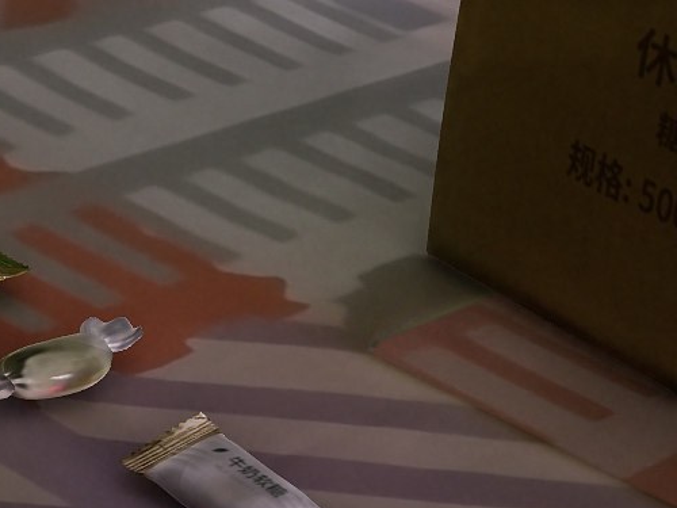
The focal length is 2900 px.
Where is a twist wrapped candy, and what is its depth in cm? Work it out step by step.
Pixel: (26, 381)
Edge pixels: (42, 341), (66, 394)
Size in the image = sqrt((66 - 42)^2 + (394 - 341)^2) = 58 px
Actual size: about 1.5 cm
Distance from the camera = focal length * actual size / size in the image = 2900 * 1.5 / 58 = 75.0 cm
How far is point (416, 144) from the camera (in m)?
0.883
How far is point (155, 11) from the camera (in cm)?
96.3
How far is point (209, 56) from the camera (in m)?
0.931
